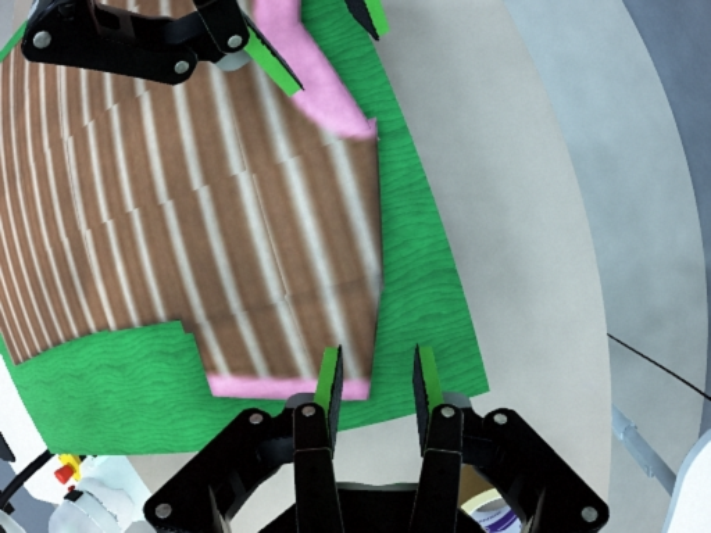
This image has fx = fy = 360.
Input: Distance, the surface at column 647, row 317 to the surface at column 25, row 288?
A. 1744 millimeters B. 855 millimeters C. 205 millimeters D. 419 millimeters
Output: A.
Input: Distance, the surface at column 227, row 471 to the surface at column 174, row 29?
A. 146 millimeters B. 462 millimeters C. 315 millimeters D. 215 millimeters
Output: A.
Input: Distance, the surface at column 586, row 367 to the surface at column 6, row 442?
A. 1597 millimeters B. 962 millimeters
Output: A.
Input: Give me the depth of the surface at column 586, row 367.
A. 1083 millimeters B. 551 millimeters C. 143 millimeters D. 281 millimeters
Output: D.
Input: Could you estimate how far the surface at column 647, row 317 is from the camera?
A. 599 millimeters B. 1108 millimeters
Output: B.
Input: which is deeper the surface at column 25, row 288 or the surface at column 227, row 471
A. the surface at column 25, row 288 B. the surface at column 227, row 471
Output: A.
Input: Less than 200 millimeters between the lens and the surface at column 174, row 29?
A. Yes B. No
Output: A.
